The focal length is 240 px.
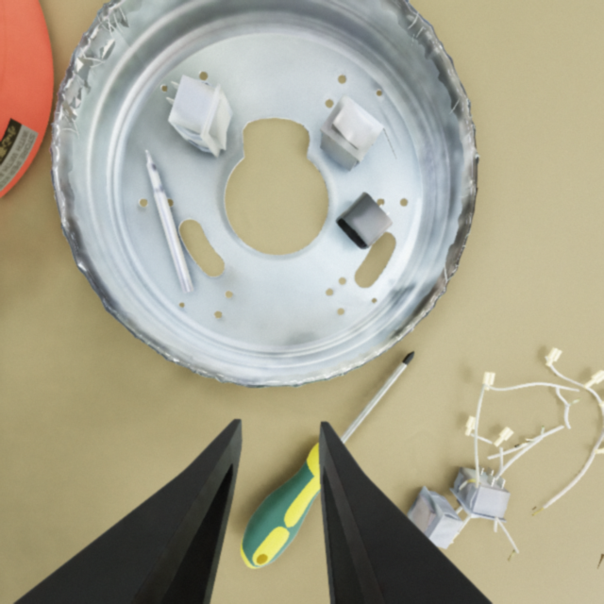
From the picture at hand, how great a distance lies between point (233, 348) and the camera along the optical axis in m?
0.18

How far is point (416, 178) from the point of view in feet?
0.57

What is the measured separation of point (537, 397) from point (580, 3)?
0.931 ft

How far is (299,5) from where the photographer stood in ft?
0.48

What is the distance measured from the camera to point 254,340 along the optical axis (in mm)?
183

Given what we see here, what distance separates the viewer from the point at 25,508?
0.19 m

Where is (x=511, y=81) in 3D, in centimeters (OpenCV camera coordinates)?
(14.5, -15.3, 16.9)

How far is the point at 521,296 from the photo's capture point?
190 mm

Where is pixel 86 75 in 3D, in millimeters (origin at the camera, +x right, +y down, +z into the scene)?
(-115, -121, 131)

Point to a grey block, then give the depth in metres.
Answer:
(345, 135), 0.143 metres

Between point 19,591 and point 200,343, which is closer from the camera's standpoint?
point 200,343

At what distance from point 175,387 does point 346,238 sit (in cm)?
17.0

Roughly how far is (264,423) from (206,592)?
0.13 meters

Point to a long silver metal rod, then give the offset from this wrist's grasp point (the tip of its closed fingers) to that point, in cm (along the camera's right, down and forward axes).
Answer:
[168,221], offset (-7.9, -10.6, 6.1)

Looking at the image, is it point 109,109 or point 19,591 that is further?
point 19,591

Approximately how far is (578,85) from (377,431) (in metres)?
0.29

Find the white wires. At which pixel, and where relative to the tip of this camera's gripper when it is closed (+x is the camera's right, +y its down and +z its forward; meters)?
(487,378), offset (0.147, 0.004, 0.082)

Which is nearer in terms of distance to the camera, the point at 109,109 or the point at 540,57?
the point at 109,109

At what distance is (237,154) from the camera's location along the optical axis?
0.17 metres

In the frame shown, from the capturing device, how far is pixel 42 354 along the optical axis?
17.7 cm
